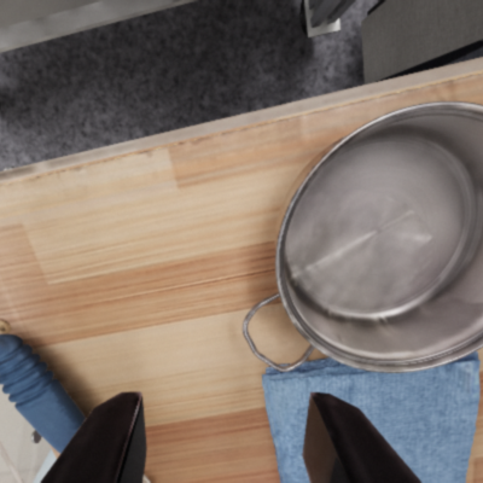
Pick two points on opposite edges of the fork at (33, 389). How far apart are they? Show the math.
True size ≈ 2.4 cm
Opposite edges: (14, 406), (53, 373)
Apparent size = √((53 - 14)² + (406 - 373)²) = 51 px
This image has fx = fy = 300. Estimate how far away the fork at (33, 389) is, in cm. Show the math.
Depth = focal length · true size / apparent size = 300 · 2.4 / 51 = 14.1 cm
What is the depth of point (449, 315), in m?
0.130
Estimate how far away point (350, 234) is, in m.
0.133
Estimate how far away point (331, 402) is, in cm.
7.7
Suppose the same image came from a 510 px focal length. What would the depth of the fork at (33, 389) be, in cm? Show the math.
Depth = focal length · true size / apparent size = 510 · 2.4 / 51 = 24.0 cm
